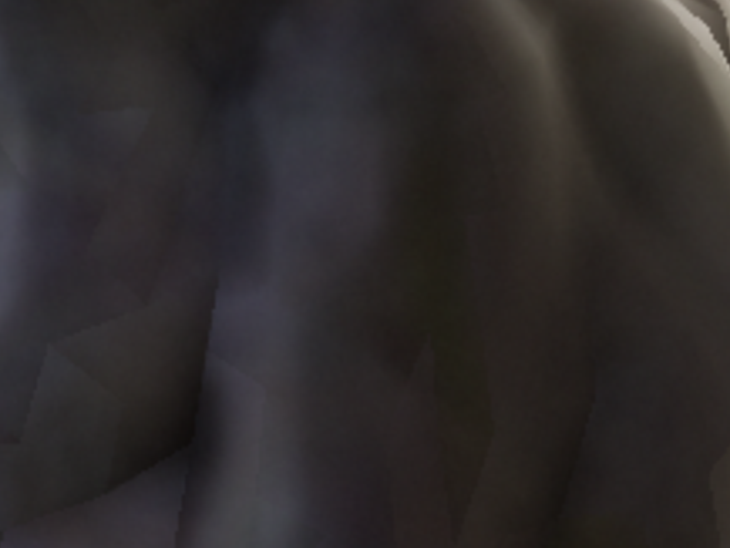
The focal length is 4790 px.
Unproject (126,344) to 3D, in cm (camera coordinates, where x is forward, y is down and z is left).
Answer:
(37.1, 0.5, 1.9)

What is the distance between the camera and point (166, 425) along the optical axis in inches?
14.63

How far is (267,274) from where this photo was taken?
0.375m

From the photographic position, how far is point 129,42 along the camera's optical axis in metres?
0.393

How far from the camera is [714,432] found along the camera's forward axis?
372 mm

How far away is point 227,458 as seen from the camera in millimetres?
369

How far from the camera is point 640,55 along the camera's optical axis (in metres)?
0.401

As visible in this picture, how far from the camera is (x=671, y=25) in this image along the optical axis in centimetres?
40.7

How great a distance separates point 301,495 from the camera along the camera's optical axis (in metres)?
0.363

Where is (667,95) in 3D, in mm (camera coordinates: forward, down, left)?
(398, -15, -25)

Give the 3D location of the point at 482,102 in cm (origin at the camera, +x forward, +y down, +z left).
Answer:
(38.2, -1.4, -0.9)

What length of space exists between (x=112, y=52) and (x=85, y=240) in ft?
0.071

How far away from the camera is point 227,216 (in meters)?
0.383
